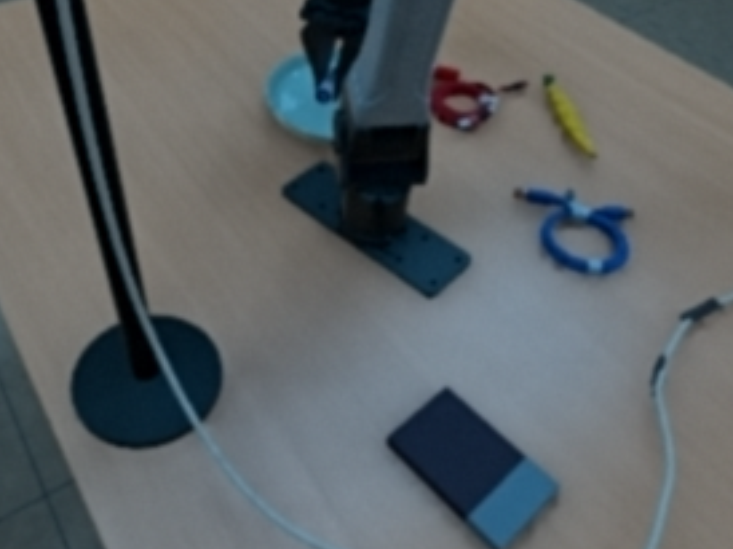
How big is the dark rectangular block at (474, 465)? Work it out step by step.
Physical size: about 10.8 cm
Edge pixels: (419, 410), (529, 520)
Apparent size = sqrt((529 - 419)^2 + (520 - 410)^2) = 156 px
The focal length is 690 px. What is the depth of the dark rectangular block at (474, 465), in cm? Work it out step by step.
Depth = focal length * physical size / apparent size = 690 * 10.8 / 156 = 47.8 cm
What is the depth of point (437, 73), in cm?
87.3
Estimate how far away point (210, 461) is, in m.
0.518
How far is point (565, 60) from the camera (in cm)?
93.0
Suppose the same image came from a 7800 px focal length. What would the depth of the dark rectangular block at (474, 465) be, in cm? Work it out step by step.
Depth = focal length * physical size / apparent size = 7800 * 10.8 / 156 = 540.0 cm
